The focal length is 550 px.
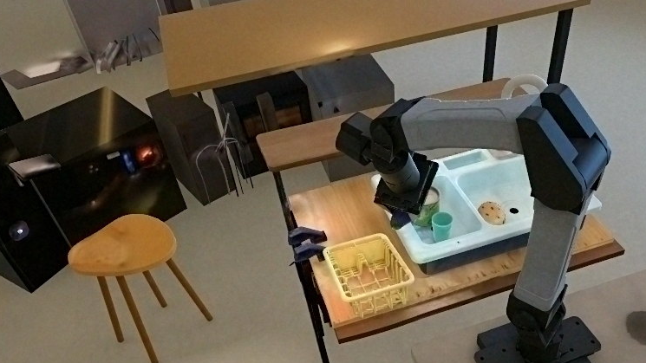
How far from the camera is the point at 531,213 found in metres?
1.11

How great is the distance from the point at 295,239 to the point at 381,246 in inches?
7.04

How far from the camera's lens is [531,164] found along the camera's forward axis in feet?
2.04

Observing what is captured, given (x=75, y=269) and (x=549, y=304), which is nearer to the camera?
(x=549, y=304)

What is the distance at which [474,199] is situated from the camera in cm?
116.1

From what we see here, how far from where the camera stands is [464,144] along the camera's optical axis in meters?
0.70

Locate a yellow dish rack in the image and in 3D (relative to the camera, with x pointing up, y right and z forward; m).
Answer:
[355, 252], at (-0.139, 0.065, 1.074)

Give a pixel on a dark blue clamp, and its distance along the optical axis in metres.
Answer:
(294, 234), 1.122 metres

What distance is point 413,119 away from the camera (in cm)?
73.3

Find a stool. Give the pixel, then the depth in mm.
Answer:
(139, 250), 1639 mm

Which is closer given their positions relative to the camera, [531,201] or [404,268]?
[404,268]

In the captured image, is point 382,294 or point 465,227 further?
point 465,227

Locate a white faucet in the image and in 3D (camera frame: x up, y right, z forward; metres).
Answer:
(515, 82), at (0.196, 0.381, 1.073)

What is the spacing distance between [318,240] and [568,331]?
0.51 metres

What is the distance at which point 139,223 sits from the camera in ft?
5.69

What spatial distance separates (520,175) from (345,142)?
0.51 meters

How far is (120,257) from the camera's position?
1.63 m

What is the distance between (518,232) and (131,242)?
1150mm

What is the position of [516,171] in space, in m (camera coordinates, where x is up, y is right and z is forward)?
(0.021, 0.420, 1.172)

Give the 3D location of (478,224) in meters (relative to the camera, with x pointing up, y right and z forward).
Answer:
(-0.083, 0.297, 1.035)

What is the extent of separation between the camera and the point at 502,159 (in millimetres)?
1162
